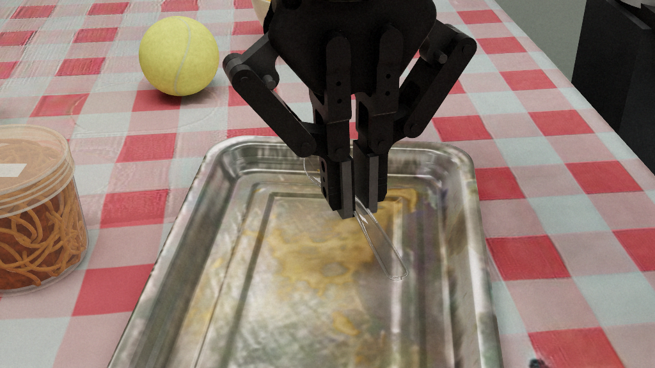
* **pixel 141,27 camera distance (cm):** 75.8
* **the yellow green tennis ball located at 187,54 camera distance (cm):** 57.5
* **pixel 622,352 camera distance (cm):** 36.2
* **the spoon located at 386,262 camera distance (cm):** 35.2
